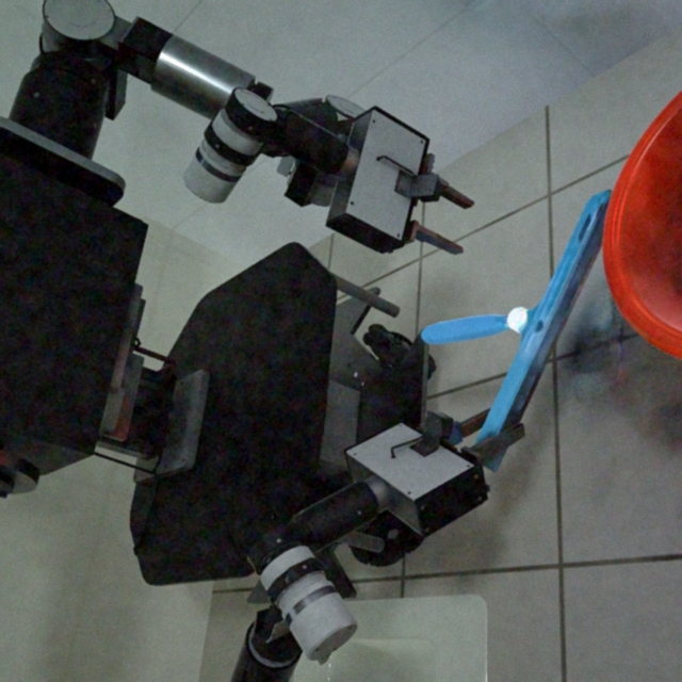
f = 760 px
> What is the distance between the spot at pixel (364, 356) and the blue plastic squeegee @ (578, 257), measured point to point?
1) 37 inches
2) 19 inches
2)
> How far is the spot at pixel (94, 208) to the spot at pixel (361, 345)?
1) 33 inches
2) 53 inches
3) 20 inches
3)
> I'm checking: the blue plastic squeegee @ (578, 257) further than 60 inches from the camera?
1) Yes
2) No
2)
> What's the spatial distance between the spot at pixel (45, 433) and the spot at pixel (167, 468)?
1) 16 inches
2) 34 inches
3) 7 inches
1)
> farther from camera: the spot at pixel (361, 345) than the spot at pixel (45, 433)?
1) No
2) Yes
2)
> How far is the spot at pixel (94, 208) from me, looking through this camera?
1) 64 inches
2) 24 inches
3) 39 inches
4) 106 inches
3)
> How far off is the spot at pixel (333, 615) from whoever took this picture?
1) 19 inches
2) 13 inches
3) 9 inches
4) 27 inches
4)
